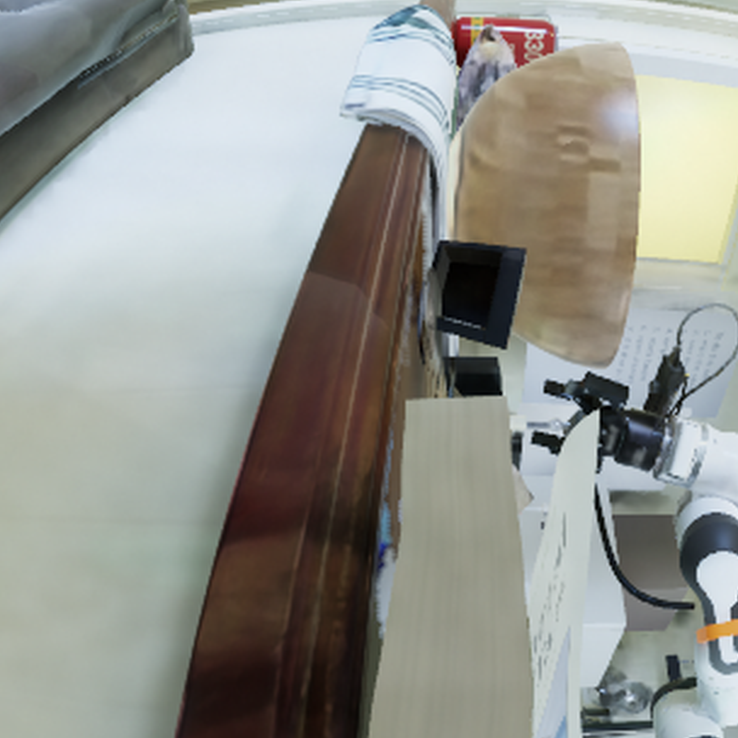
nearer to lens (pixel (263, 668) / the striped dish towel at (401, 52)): pixel (263, 668)
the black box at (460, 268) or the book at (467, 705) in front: the book
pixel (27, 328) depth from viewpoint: 39.5cm
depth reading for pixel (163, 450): 29.9cm
